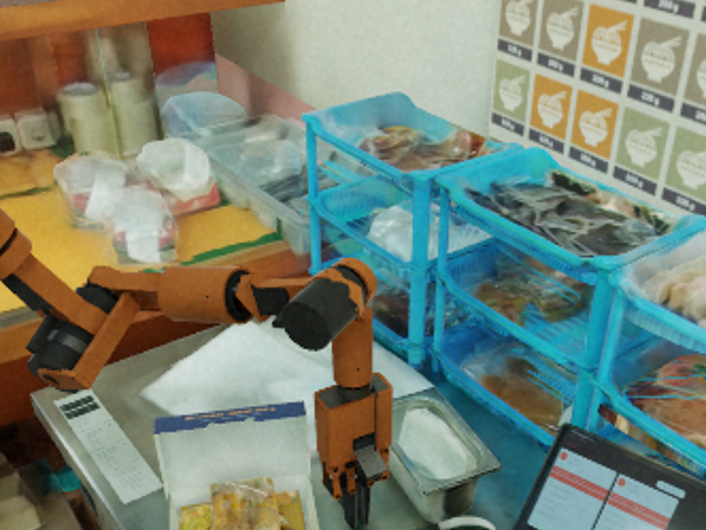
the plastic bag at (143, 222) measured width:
12.7 centimeters.
